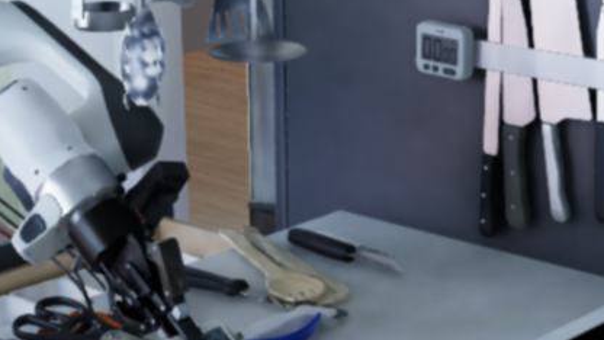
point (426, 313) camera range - 1.86 meters.
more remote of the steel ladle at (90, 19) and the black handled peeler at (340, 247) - The black handled peeler.
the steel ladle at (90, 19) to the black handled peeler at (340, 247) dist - 0.68 meters.
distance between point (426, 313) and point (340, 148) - 0.44 meters.
